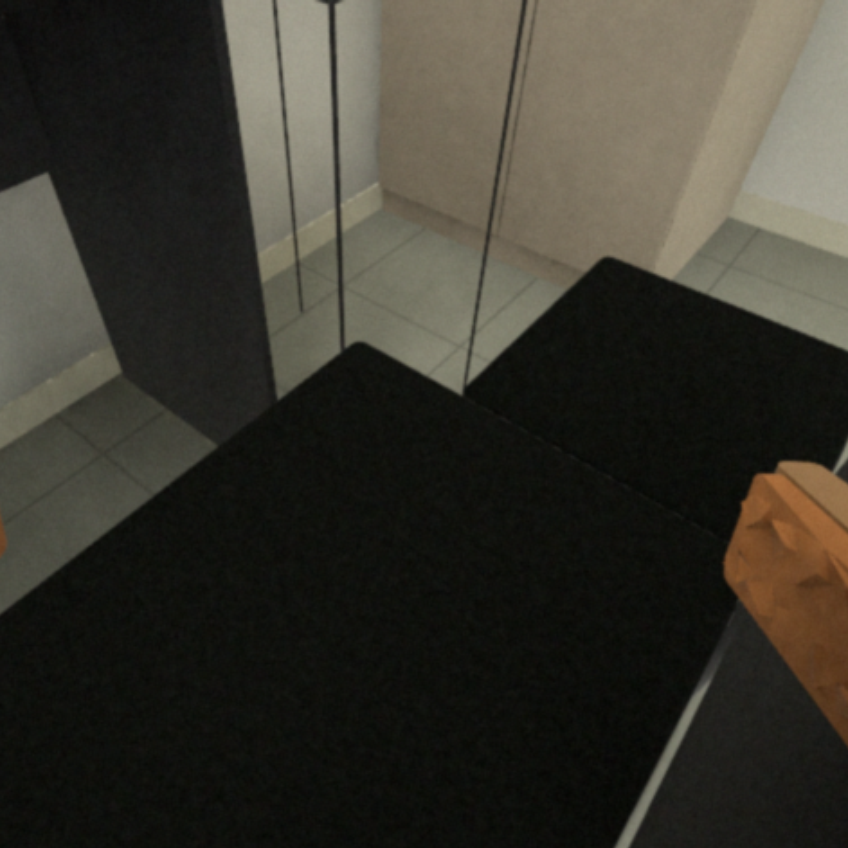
In the wrist view, how should the gripper be shifted to sit in line with point (260, 805), in m? Answer in JSON. Count left and up as positive.
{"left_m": 0.072, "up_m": -0.373}
fingertips—point (451, 845) distance, in m? Answer in JSON.
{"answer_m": 0.438}
How far is point (260, 805) beyond where the jaws currently end, along the gripper axis, in m? Answer in JSON.
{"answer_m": 0.226}
